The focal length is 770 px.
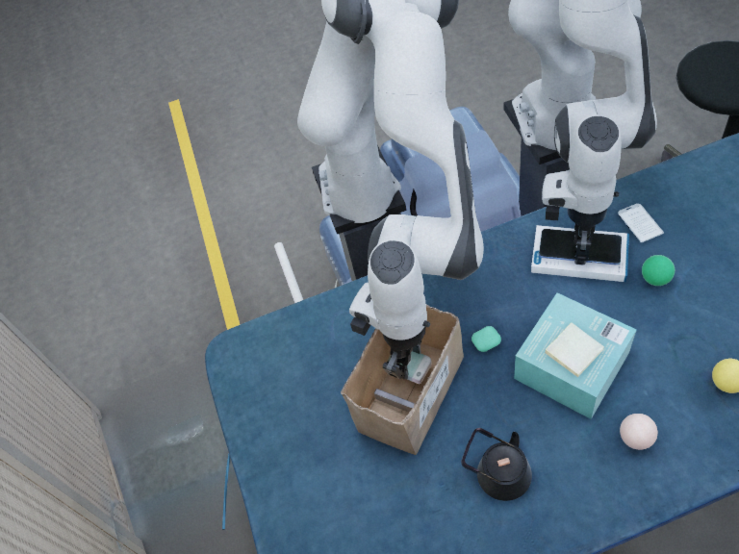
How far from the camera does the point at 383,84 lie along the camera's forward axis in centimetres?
114.6

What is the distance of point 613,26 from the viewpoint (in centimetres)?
124.7

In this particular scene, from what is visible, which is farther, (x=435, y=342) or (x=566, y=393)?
(x=435, y=342)

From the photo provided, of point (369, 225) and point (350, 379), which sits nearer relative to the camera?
point (350, 379)

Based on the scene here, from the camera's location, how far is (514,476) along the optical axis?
4.355 feet

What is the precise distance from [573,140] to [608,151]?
7.0 centimetres

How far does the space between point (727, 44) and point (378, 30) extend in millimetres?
1622

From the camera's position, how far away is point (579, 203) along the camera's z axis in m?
1.435

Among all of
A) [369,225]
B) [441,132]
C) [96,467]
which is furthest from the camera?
[96,467]

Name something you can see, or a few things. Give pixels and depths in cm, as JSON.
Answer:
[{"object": "green ball", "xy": [659, 271], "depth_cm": 151.9}, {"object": "black kettle", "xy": [492, 490], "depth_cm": 134.9}, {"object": "white usb hub box", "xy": [596, 271], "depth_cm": 157.7}]

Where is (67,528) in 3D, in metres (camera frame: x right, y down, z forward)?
(-0.651, 0.543, 1.655)

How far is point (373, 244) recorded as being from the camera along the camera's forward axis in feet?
4.125

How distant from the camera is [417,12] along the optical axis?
114.0 centimetres

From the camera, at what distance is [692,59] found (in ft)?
7.562

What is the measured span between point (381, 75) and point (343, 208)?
0.605 metres

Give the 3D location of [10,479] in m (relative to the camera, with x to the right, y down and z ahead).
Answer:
(-0.700, 0.395, 1.494)

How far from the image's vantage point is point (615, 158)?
4.398 feet

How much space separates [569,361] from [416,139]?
0.507 meters
